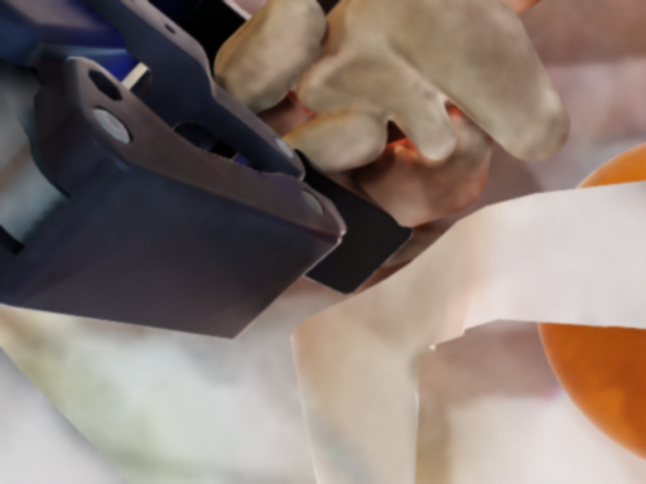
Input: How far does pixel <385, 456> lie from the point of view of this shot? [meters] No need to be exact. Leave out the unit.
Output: 0.15
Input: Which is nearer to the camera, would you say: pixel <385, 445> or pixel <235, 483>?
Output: pixel <385, 445>
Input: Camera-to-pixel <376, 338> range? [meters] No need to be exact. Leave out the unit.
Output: 0.16
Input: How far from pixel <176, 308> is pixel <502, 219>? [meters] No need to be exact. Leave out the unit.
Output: 0.05
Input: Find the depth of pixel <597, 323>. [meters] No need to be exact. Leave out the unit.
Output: 0.13
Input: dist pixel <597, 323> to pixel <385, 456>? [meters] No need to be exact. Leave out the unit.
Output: 0.04
